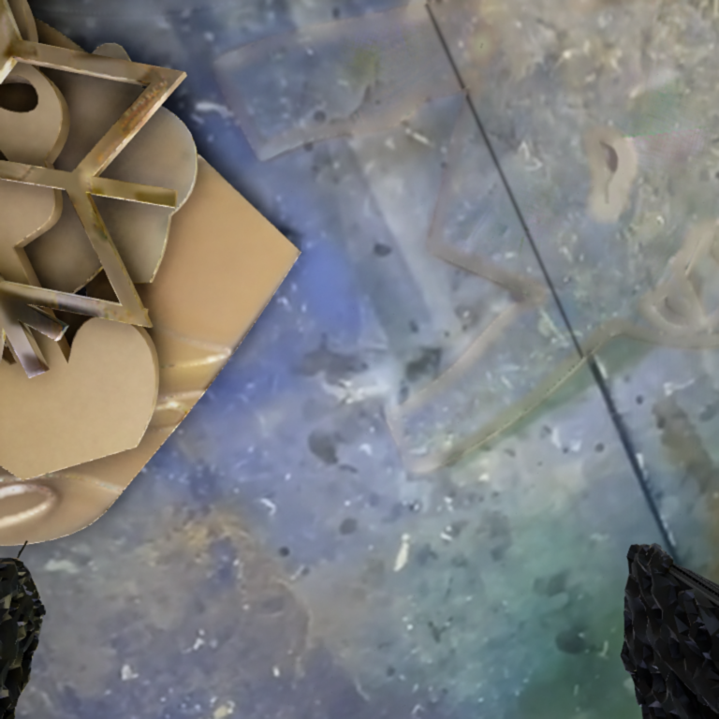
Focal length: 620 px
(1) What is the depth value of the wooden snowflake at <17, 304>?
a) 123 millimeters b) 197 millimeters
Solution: b
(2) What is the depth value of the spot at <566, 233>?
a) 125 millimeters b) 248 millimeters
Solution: b
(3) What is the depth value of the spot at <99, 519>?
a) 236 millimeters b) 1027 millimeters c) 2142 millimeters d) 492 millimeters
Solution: a
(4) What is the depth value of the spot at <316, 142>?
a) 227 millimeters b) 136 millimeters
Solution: a
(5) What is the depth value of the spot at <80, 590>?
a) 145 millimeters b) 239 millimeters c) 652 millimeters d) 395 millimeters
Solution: b
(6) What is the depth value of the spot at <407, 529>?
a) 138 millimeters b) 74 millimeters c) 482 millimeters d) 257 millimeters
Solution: d
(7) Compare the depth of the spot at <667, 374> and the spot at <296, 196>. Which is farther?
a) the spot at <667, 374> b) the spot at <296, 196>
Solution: a
